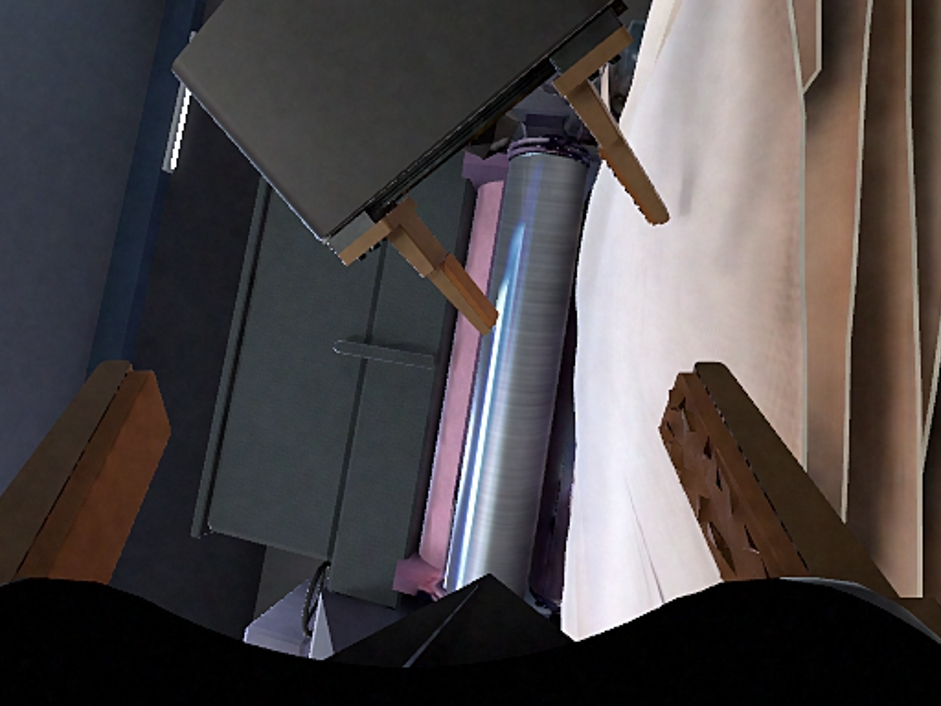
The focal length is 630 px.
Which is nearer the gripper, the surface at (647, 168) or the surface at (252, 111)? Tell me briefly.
The answer is the surface at (252, 111).
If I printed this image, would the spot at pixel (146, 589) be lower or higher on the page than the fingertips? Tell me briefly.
In the image, the spot at pixel (146, 589) appears lower than the fingertips.
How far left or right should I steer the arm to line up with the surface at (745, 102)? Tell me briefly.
0.08 meters right, approximately.
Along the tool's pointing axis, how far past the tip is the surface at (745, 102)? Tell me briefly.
About 0.08 meters.
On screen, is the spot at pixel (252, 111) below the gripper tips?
No.
